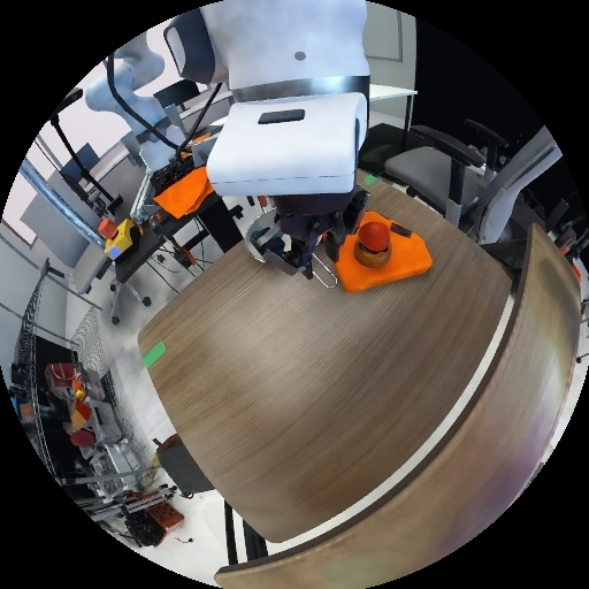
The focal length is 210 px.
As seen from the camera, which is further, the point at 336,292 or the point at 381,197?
the point at 381,197

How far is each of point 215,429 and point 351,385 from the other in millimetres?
201

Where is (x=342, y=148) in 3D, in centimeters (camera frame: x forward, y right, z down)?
(6.1, 1.7, -5.2)

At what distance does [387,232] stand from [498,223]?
66.6cm

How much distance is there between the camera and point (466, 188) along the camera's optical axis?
603 mm

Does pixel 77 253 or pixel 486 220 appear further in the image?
pixel 77 253

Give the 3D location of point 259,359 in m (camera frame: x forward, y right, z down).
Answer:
(0.280, -0.049, 0.091)

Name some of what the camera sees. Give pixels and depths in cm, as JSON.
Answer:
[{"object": "red rounded toy", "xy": [380, 239], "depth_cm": 25.5}, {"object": "orange cloth", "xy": [185, 190], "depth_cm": 39.5}, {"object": "yellow emergency stop box", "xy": [123, 237], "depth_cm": 33.5}, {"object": "grey office chair", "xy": [495, 201], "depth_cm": 39.3}]

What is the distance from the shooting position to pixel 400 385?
231 millimetres

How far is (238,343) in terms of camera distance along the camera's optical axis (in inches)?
11.60

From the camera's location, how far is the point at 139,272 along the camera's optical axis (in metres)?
1.444

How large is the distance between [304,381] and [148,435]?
51.98 inches

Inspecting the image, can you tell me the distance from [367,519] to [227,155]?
0.233 metres

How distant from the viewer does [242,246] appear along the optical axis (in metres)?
0.376

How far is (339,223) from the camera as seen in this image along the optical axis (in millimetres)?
200

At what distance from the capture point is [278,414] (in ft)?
0.794

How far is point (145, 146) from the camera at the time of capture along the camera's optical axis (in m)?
0.393

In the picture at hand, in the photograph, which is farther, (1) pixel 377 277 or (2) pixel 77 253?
(2) pixel 77 253
